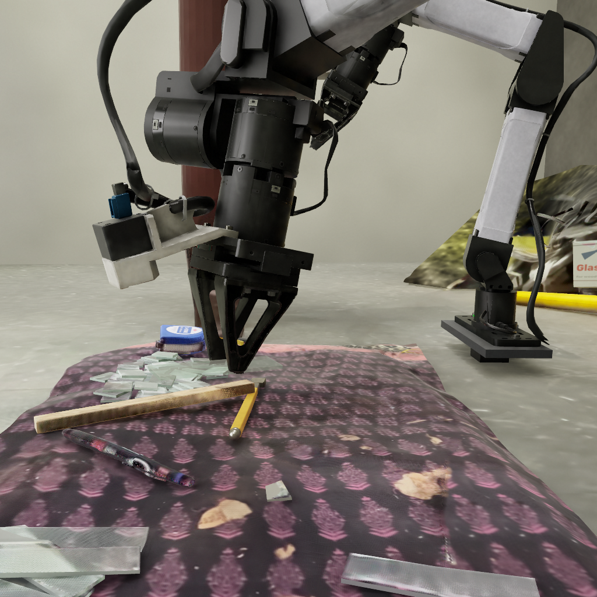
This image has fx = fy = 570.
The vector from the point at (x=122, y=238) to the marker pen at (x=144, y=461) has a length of 6.8 inches.
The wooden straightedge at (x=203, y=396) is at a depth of 22.8 inches.
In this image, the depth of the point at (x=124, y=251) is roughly 15.2 inches.
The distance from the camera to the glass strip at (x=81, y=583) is 11.8 inches.
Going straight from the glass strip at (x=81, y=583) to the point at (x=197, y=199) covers 9.9 inches.
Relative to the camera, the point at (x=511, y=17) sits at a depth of 32.6 inches.
